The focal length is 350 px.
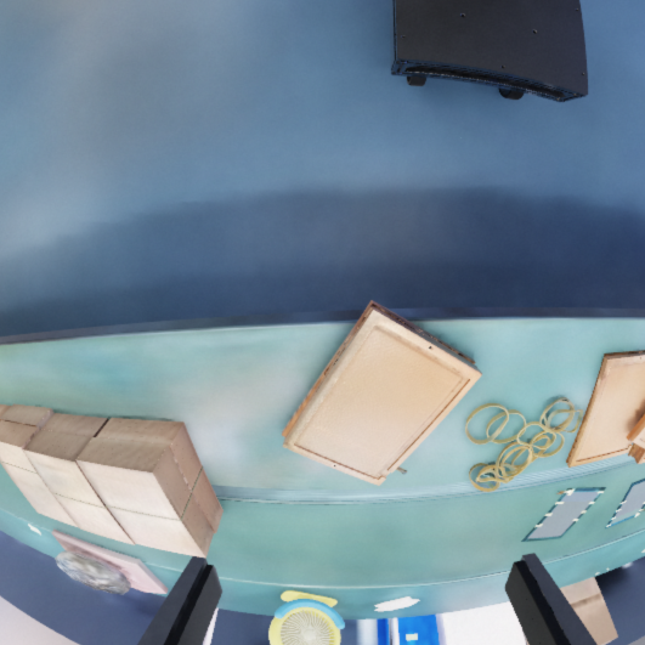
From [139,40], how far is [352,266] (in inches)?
48.92

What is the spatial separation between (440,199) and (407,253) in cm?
21.8

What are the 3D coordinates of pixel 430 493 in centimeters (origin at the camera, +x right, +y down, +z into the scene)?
(19.8, 31.9, 56.5)

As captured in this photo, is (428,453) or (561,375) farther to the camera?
(428,453)

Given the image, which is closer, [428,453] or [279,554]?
[428,453]

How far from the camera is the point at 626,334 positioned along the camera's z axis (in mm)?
404

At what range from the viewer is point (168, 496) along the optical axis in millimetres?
452

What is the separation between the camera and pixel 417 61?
60.9 cm

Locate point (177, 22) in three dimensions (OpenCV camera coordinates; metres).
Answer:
(-0.556, -1.097, 0.854)

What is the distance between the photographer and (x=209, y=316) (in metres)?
1.305

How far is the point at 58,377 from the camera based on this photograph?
1.750 feet

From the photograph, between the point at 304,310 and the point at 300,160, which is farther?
the point at 304,310

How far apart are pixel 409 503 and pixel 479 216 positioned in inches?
37.03

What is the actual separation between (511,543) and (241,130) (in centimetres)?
146.6

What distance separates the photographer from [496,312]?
0.435 m

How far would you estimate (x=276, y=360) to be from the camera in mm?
473

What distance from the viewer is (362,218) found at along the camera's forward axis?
3.652ft
